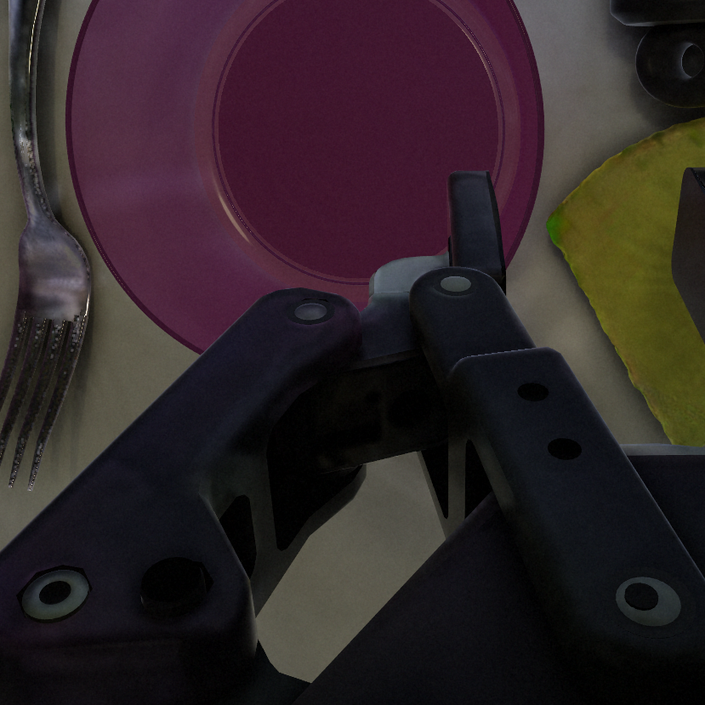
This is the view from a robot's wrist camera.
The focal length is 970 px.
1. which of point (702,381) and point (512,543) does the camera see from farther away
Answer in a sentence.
Point (702,381) is deeper.
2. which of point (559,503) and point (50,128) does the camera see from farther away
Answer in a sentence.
Point (50,128) is deeper.
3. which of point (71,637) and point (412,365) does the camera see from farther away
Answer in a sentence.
Point (412,365) is deeper.
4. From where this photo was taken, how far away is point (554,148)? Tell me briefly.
Looks like 252 mm.
